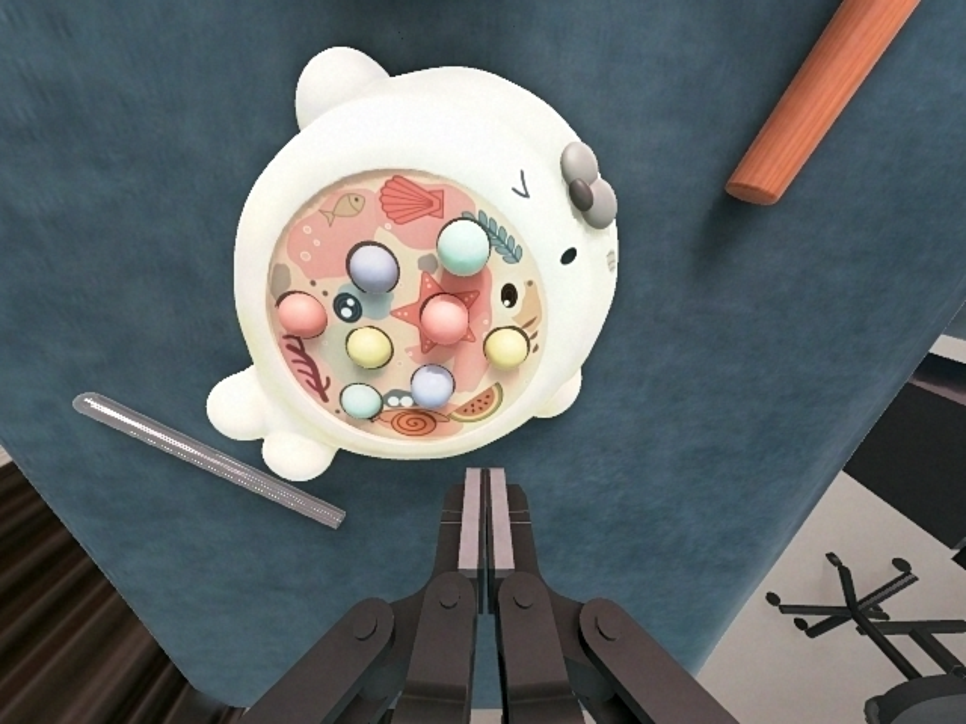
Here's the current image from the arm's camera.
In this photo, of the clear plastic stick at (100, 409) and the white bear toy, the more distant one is the clear plastic stick.
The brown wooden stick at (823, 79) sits 14.1 cm from the camera.
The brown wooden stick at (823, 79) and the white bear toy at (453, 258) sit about 18.3 cm from each other.
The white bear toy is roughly 18.6 cm across.
